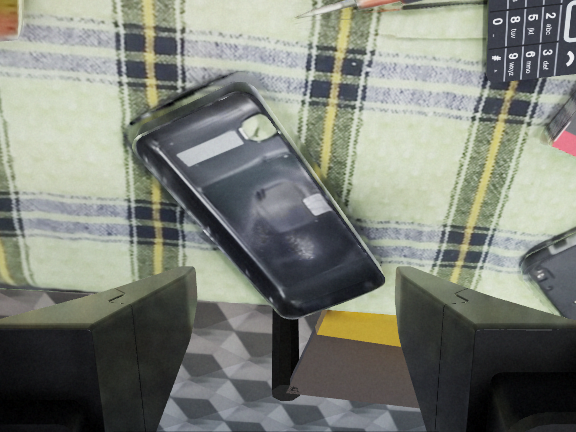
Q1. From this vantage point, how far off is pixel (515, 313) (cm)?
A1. approximately 16 centimetres

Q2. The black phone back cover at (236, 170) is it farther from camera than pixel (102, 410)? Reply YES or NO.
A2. YES

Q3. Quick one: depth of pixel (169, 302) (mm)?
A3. approximately 194 millimetres

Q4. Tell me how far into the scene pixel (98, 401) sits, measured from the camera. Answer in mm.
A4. approximately 156 millimetres

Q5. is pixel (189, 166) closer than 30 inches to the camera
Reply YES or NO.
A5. YES

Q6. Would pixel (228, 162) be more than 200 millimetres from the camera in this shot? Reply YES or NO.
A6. YES

